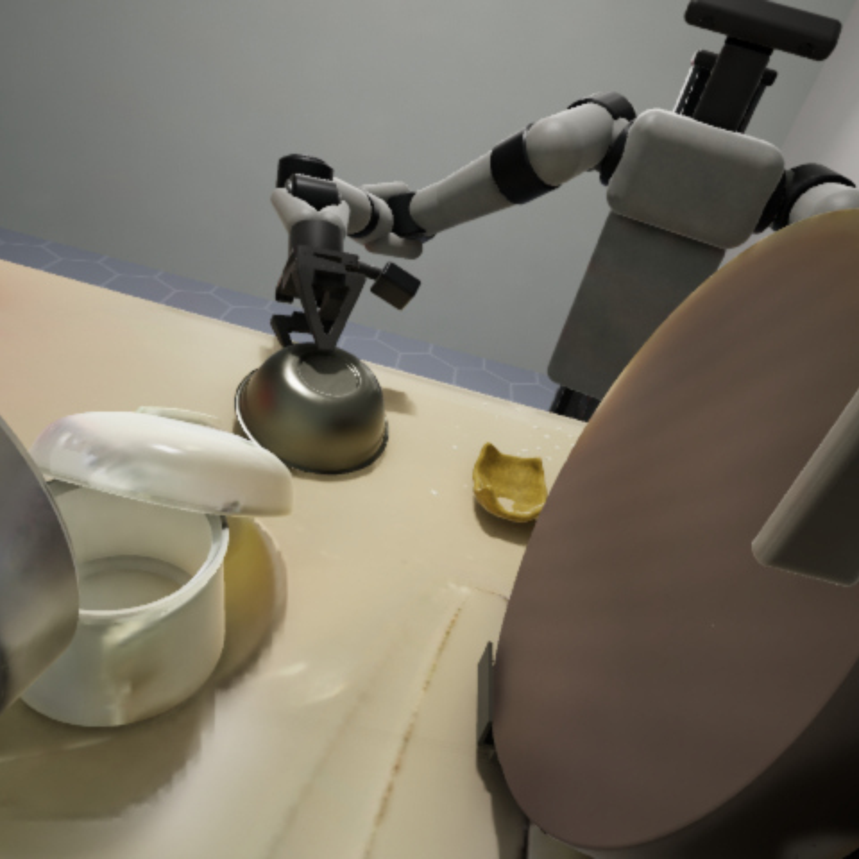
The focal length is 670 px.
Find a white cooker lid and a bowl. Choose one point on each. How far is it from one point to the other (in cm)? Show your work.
White cooker lid: at (108, 455), depth ≈ 38.2 cm
Bowl: at (283, 414), depth ≈ 59.2 cm
Offset across the image ≈ 6.5 cm
Depth offset = 59.2 − 38.2 = 21.0 cm
Total distance = √(offset across the image² + depth offset²) = √(6.5² + 21.0²) = 22.0 cm
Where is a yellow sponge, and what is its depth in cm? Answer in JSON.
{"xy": [489, 473], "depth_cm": 65.9}
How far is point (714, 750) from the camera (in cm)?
22.5
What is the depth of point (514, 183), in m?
0.879
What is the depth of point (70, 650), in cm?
34.0
